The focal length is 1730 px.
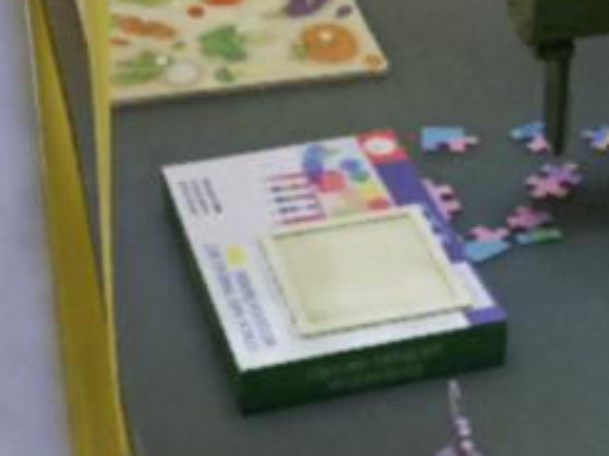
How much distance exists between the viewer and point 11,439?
48.9cm

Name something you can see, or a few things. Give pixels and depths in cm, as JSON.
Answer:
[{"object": "wooden puzzle tray", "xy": [330, 267], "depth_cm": 107.6}]

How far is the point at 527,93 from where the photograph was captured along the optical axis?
131.6 centimetres

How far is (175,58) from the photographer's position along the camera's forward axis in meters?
1.346

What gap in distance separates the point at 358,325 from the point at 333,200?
135 mm

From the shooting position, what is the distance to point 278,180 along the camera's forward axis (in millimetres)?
1157

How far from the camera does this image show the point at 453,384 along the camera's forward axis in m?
0.895

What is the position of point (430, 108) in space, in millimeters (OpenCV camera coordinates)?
(95, -90, 1299)

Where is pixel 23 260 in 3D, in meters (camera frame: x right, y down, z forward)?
(-0.074, 0.009, 0.454)

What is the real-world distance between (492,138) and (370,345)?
29.8 centimetres

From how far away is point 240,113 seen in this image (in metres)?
1.295

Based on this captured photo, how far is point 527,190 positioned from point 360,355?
24.8cm

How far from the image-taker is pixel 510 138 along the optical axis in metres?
1.265

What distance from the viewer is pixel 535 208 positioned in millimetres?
1194
